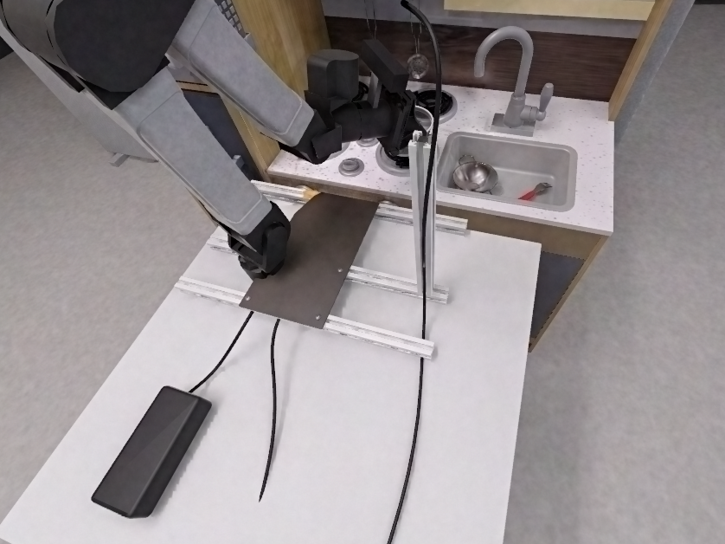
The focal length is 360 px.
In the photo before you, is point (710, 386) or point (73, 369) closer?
point (710, 386)

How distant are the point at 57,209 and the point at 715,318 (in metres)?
2.656

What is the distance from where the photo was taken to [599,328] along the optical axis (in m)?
1.061

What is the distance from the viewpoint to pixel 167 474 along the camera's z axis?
1.431 ft

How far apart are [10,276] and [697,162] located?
2.870 meters

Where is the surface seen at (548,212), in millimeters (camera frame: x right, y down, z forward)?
(345, -107, 609)

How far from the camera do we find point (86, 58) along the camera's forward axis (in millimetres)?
273

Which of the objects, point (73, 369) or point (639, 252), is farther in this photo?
point (73, 369)

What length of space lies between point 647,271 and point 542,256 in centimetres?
77.8

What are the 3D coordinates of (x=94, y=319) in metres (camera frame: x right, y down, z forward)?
(-0.944, 0.173, 1.432)

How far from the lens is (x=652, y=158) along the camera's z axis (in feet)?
4.588

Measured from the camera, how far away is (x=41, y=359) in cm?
137.4

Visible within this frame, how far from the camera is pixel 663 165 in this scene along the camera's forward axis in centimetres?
137.1

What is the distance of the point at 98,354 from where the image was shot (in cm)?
134.5

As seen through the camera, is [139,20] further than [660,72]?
No

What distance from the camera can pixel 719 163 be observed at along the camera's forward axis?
1326mm

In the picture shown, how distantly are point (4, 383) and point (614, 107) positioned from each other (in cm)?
195.6
